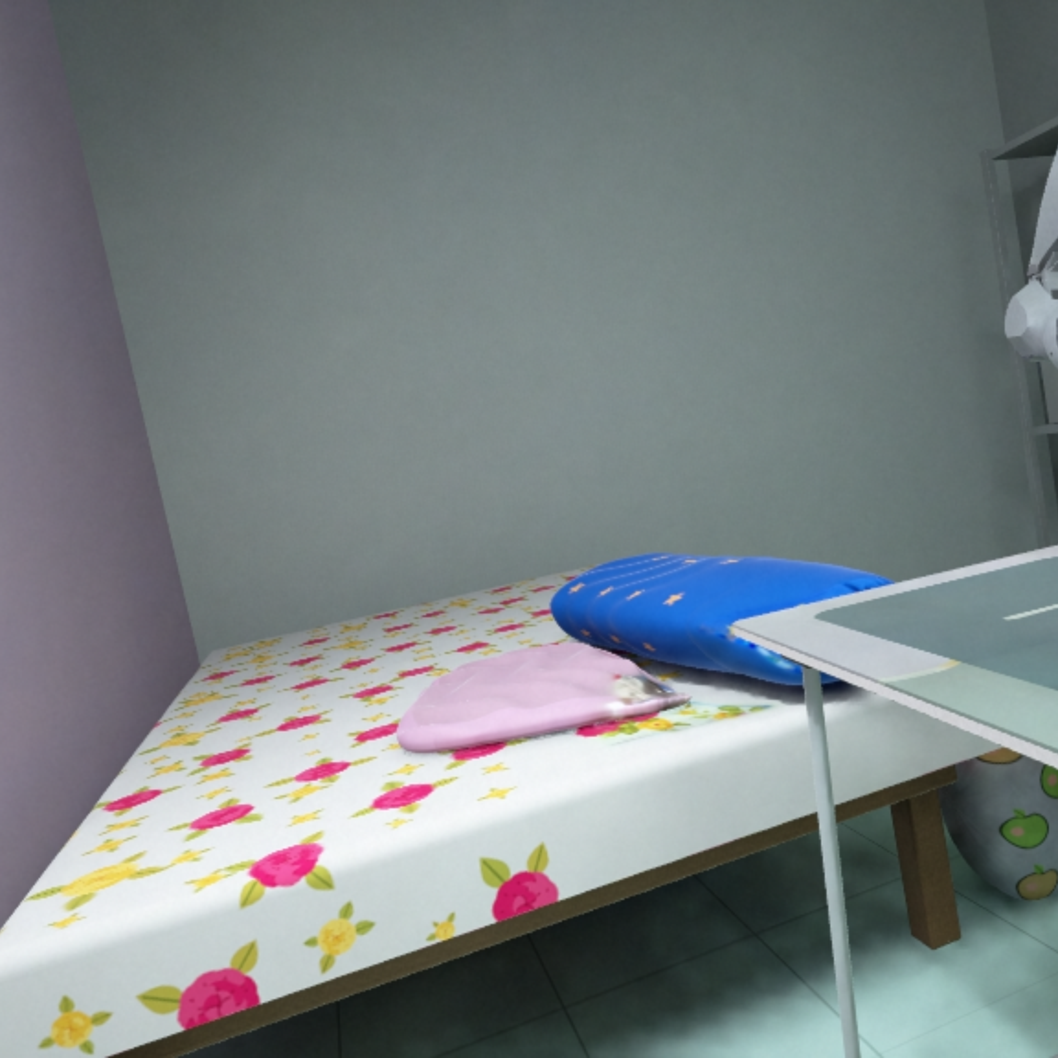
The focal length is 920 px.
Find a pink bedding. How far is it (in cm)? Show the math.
Position in the image: (450, 722)
Opposite edges: (404, 714), (644, 671)
Span in the image = sqrt((644 - 404)^2 + (714 - 671)^2) = 244 px
Real span: about 33.0 cm
Depth = focal length * real span / span in the image = 920 * 33.0 / 244 = 124.4 cm
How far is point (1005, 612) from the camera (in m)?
0.747
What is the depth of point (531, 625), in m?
2.011
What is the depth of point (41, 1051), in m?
0.814
